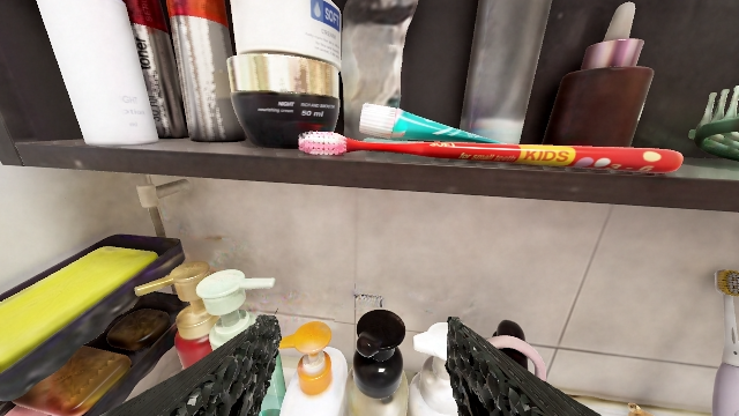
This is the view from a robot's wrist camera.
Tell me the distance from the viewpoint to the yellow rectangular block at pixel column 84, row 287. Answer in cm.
18.8 centimeters
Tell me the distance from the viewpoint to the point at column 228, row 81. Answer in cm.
18.5 centimeters
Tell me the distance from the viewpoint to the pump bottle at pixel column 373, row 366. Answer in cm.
20.6 centimeters
